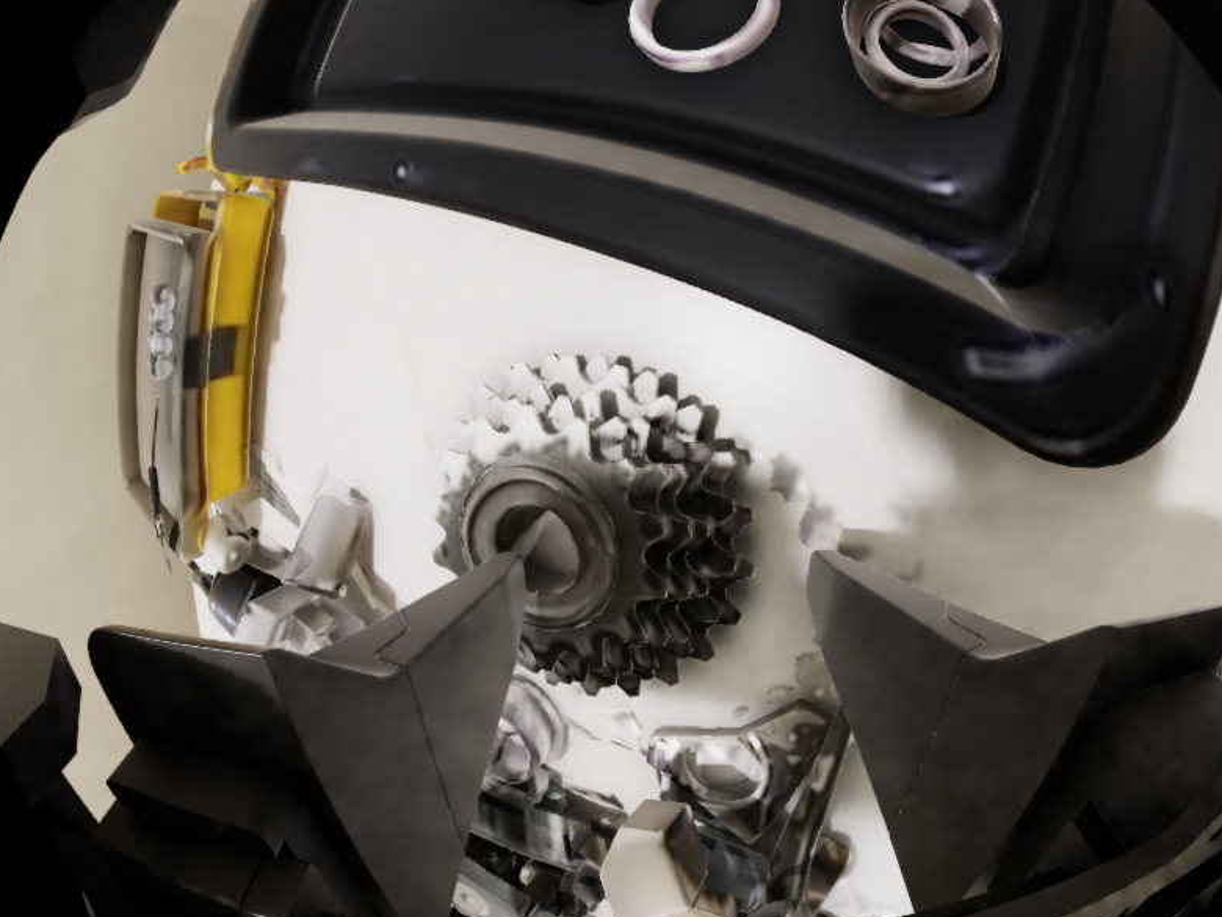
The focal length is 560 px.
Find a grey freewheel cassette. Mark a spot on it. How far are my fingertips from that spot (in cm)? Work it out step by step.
Where the fingertips would meet: pixel (668, 577), depth ≈ 11.3 cm
Grey freewheel cassette: pixel (517, 474), depth ≈ 12.0 cm
Forward = object depth − fingertip depth = 12.0 − 11.3 = 0.7 cm
Right of the fingertips ≈ -3.2 cm
Down from the fingertips ≈ -2.1 cm
Distance = √(forward² + right² + down²) = √(0.7² + (-3.2)² + (-2.1)²) = 3.9 cm
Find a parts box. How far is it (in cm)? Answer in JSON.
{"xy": [193, 392], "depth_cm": 17.3}
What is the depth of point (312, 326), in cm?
18.2
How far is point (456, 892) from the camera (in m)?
0.16
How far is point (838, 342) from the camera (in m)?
0.09
